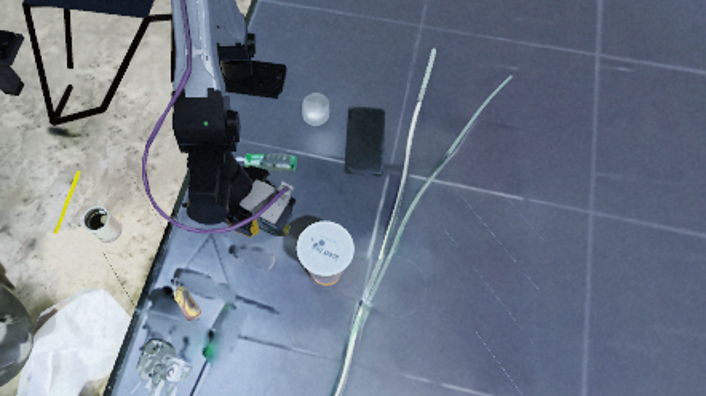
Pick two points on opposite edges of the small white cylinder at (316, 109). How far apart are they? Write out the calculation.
True span ≈ 6.7 cm
Opposite edges: (316, 93), (316, 125)
Apparent span = 125 - 93 = 32 px
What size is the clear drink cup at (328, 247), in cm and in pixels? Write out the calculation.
True span ≈ 8.9 cm
Opposite edges: (306, 269), (346, 230)
Apparent span = √((346 - 306)² + (269 - 230)²) = 56 px
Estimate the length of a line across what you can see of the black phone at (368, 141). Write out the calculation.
True span ≈ 7.7 cm
Opposite edges: (346, 140), (384, 142)
Apparent span = √((384 - 346)² + (142 - 140)²) = 38 px
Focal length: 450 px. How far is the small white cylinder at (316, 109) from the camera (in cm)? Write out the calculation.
Depth = focal length × true span / apparent span = 450 × 6.7 / 32 = 94.2 cm
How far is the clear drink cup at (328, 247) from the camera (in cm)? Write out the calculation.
Depth = focal length × true span / apparent span = 450 × 8.9 / 56 = 71.5 cm
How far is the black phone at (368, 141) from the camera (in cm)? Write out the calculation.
Depth = focal length × true span / apparent span = 450 × 7.7 / 38 = 91.2 cm
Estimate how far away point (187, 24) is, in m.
0.55
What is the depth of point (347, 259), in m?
0.70
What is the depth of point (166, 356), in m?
0.75
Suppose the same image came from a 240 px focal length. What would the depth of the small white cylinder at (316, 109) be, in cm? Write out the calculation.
Depth = focal length × true span / apparent span = 240 × 6.7 / 32 = 50.2 cm
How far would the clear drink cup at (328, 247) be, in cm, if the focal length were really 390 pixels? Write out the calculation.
Depth = focal length × true span / apparent span = 390 × 8.9 / 56 = 62.0 cm
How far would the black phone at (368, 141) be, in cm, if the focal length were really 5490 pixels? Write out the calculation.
Depth = focal length × true span / apparent span = 5490 × 7.7 / 38 = 1112.4 cm
